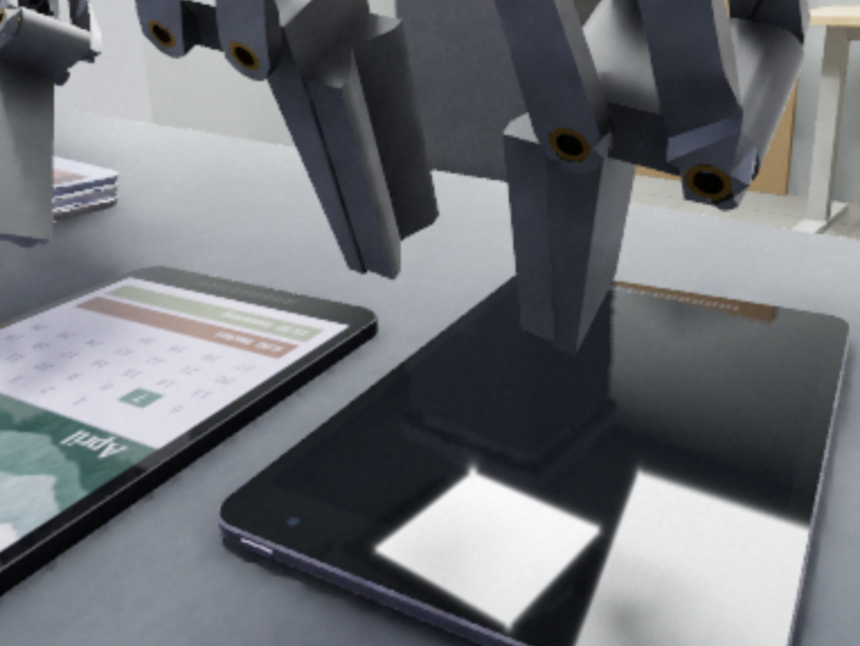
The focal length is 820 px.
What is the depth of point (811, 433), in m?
0.232
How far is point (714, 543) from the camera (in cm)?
18.9
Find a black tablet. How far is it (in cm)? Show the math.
Pixel: (690, 446)
Opposite edges: (304, 438), (812, 536)
Span in the image = sqrt((812 - 304)^2 + (536 - 438)^2) = 517 px
True span: about 13.3 cm
Depth = focal length * true span / span in the image = 820 * 13.3 / 517 = 21.1 cm
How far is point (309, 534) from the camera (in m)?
0.196
